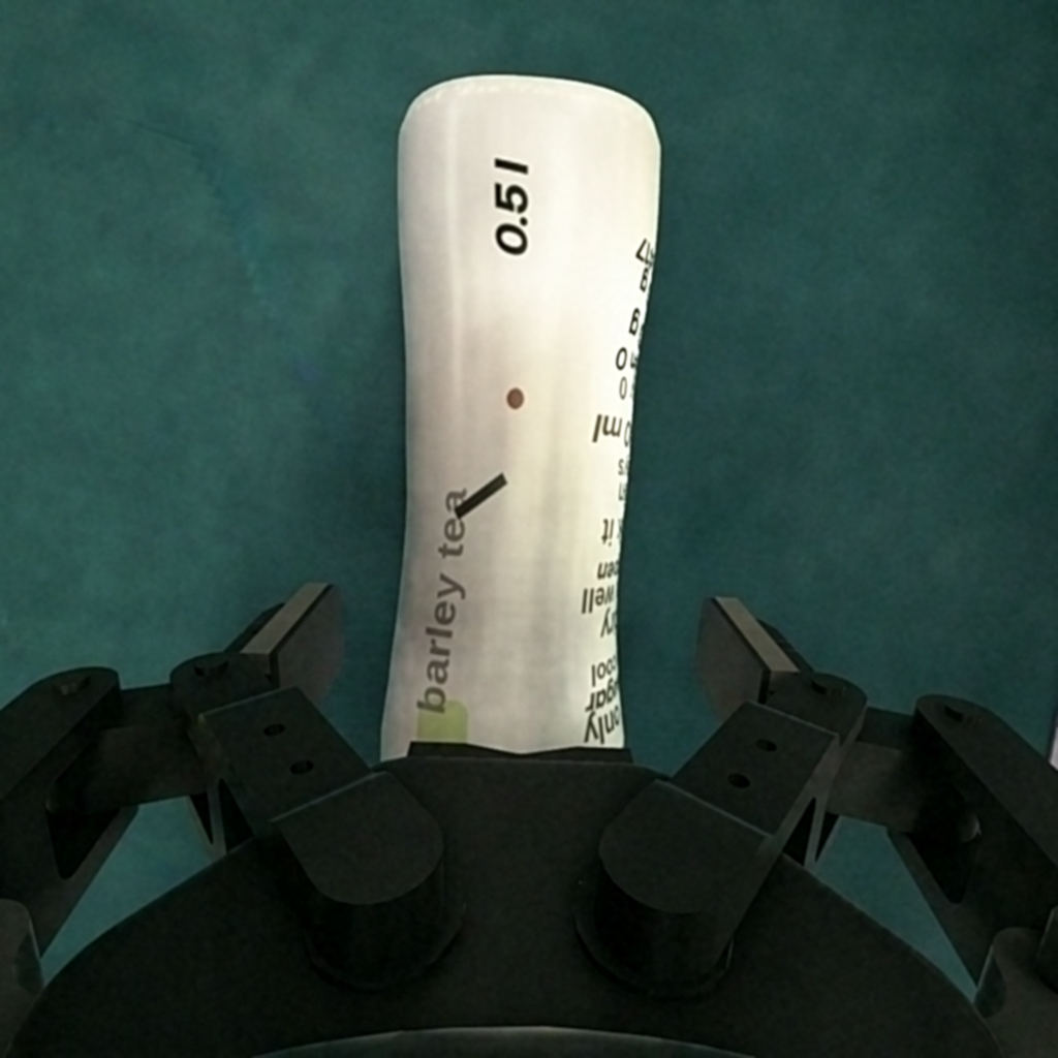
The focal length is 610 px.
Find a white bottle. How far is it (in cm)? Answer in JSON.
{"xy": [531, 160], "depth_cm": 11.9}
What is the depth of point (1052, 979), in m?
0.061
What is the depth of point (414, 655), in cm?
13.4
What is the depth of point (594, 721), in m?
0.136
